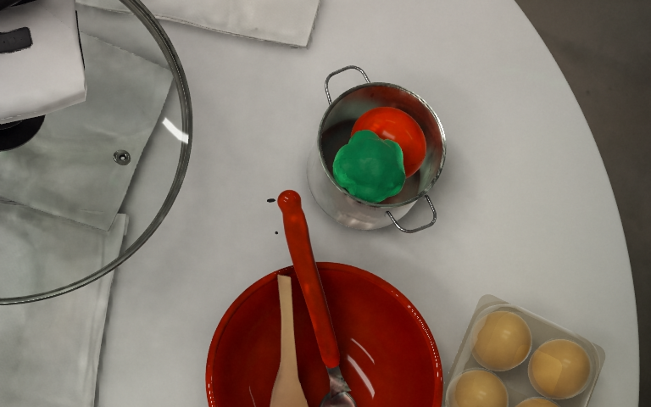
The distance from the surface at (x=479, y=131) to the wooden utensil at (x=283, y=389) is 26.2 cm.
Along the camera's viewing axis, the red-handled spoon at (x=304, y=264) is 94.2 cm out.
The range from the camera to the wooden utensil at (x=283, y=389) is 95.8 cm.
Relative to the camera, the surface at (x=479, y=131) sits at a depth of 107.1 cm.
